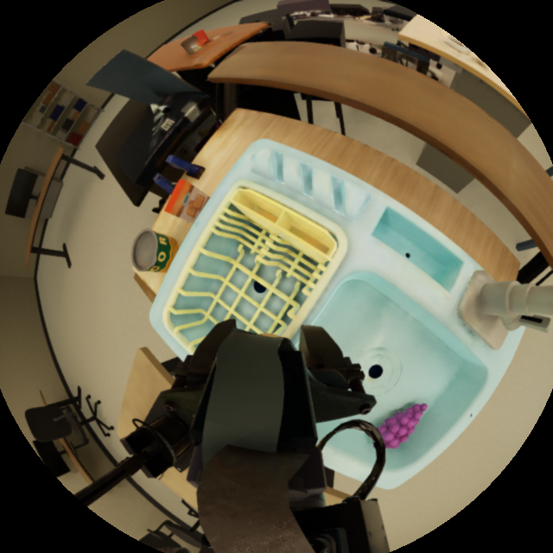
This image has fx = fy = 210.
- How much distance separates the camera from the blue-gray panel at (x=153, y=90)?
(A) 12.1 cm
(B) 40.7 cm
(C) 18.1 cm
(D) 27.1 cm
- B
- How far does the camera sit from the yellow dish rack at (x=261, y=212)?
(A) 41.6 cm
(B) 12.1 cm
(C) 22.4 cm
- C
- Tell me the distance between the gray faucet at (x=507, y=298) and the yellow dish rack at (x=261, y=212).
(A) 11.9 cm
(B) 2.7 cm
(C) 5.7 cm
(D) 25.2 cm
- D
